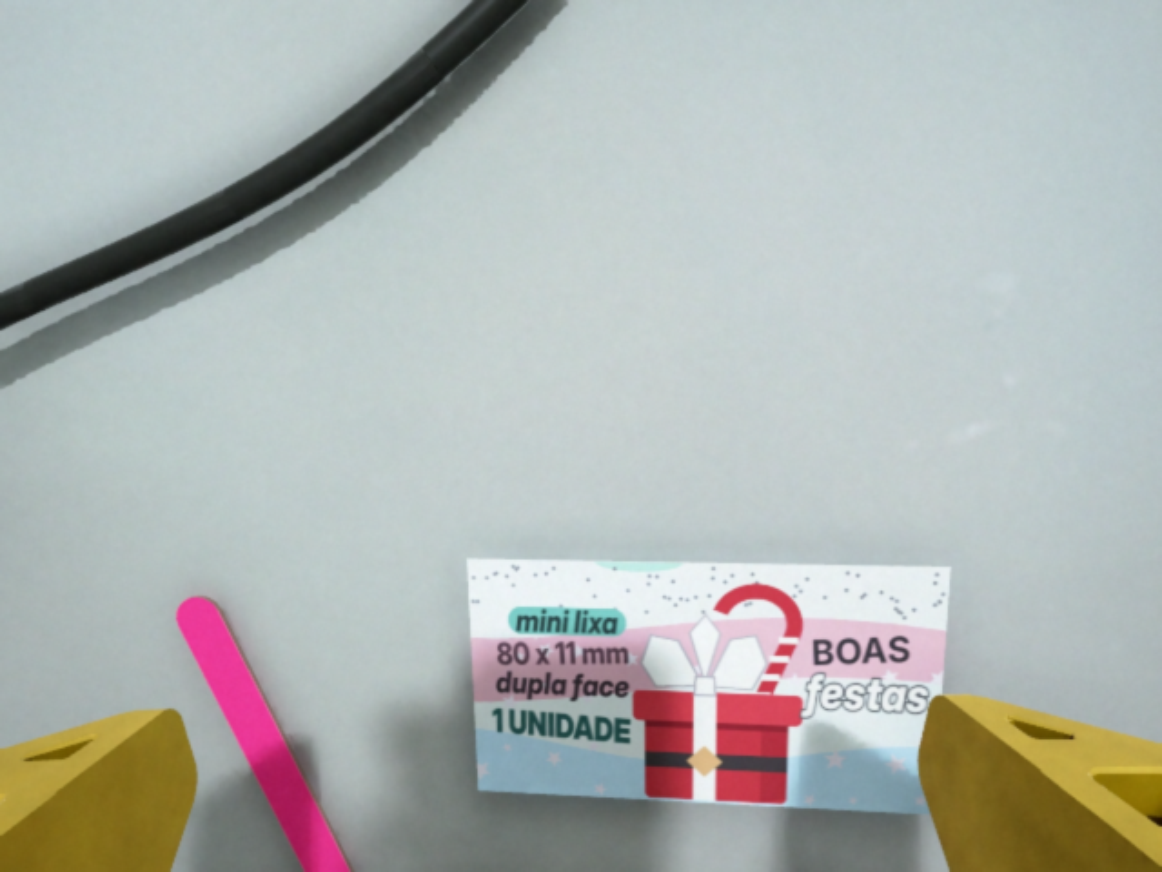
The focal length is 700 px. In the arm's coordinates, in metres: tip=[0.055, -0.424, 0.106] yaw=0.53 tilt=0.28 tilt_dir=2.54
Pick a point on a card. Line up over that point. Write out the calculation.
Card: at (545, 653)
Going straight down, the gripper lands at: (591, 594)
Offset right in the image ≈ -0.009 m
Offset up in the image ≈ -0.012 m
Image right, in the arm's axes = (cos(yaw), sin(yaw)) = (cos(0.53), sin(0.53)) = (0.863, 0.506)
Image up, in the arm's axes = (-sin(yaw), cos(yaw)) = (-0.506, 0.863)
Move = offset right × image right + offset up × image up = -0.009 × (0.863, 0.506) + (-0.012) × (-0.506, 0.863) = (-0.002, -0.015) m
New position = tip + move = (0.055, -0.424) + (-0.002, -0.015) = (0.053, -0.439) m
Length of the move = √((-0.002)² + (-0.015)²) = 0.015 m
Lined up to begin with (within 0.02 m)? 0.015 < 0.02, so yes
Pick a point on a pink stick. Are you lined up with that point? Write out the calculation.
Pink stick: at (287, 792)
Going straight down, the gripper lands at: (591, 594)
Offset right in the image ≈ -0.066 m
Offset up in the image ≈ -0.047 m
Image right, in the arm's axes = (cos(yaw), sin(yaw)) = (cos(0.53), sin(0.53)) = (0.863, 0.506)
Image up, in the arm's axes = (-sin(yaw), cos(yaw)) = (-0.506, 0.863)
Move = offset right × image right + offset up × image up = -0.066 × (0.863, 0.506) + (-0.047) × (-0.506, 0.863) = (-0.033, -0.074) m
New position = tip + move = (0.055, -0.424) + (-0.033, -0.074) = (0.022, -0.498) m
Length of the move = √((-0.033)² + (-0.074)²) = 0.081 m
Lined up (within 0.02 m)? 0.081 ≥ 0.02, so no
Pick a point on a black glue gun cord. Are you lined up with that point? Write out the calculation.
Black glue gun cord: at (256, 186)
Going straight down, the gripper lands at: (591, 594)
Offset right in the image ≈ -0.056 m
Offset up in the image ≈ 0.076 m
Image right, in the arm's axes = (cos(yaw), sin(yaw)) = (cos(0.53), sin(0.53)) = (0.863, 0.506)
Image up, in the arm's axes = (-sin(yaw), cos(yaw)) = (-0.506, 0.863)
Move = offset right × image right + offset up × image up = -0.056 × (0.863, 0.506) + 0.076 × (-0.506, 0.863) = (-0.087, 0.037) m
New position = tip + move = (0.055, -0.424) + (-0.087, 0.037) = (-0.032, -0.387) m
Length of the move = √((-0.087)² + 0.037²) = 0.095 m
Lined up (within 0.02 m)? 0.095 ≥ 0.02, so no
